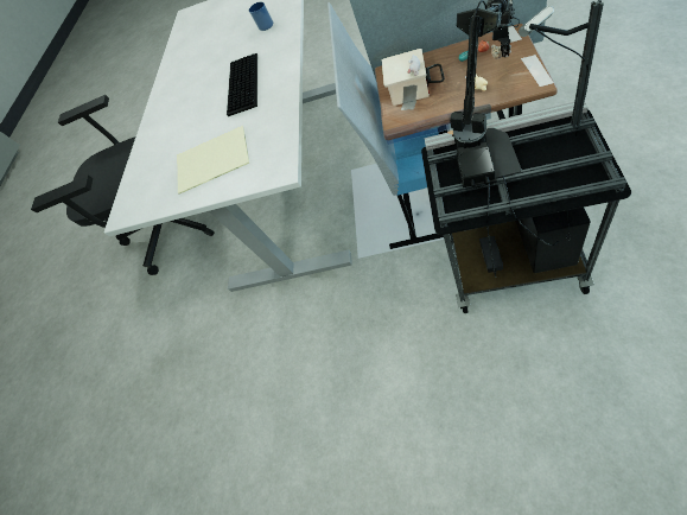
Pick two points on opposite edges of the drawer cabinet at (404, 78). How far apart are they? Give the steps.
Physical size ≈ 20.1 cm
Edge pixels: (400, 54), (410, 110)
Apparent size = √((410 - 400)² + (110 - 54)²) = 57 px
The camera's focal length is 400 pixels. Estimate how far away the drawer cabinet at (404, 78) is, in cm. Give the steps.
Depth = focal length × physical size / apparent size = 400 × 20.1 / 57 = 141.1 cm
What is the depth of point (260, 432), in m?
1.653
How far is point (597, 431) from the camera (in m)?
1.358
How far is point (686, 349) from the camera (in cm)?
141.1
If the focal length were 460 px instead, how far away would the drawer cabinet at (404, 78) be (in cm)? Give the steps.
Depth = focal length × physical size / apparent size = 460 × 20.1 / 57 = 162.2 cm
